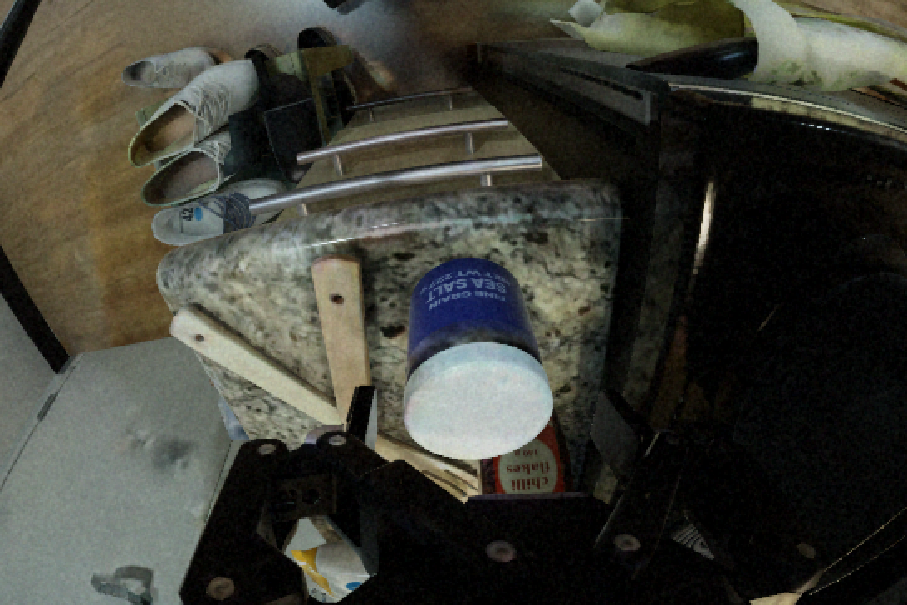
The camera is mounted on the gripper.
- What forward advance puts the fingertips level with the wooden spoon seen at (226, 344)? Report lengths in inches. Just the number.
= 3.2
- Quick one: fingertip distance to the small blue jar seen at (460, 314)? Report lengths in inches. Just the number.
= 1.5
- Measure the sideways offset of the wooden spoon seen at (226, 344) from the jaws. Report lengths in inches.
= left by 5.7
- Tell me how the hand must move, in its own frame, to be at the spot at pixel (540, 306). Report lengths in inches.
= right by 1.7, up by 0.7 and forward by 3.3
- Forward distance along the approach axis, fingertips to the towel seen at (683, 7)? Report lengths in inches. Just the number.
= 4.1
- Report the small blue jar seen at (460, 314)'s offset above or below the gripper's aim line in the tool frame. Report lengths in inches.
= up by 1.1
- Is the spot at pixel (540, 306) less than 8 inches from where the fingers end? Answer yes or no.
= yes
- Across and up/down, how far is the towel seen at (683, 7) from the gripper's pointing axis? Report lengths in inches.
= right by 6.2 and up by 9.3
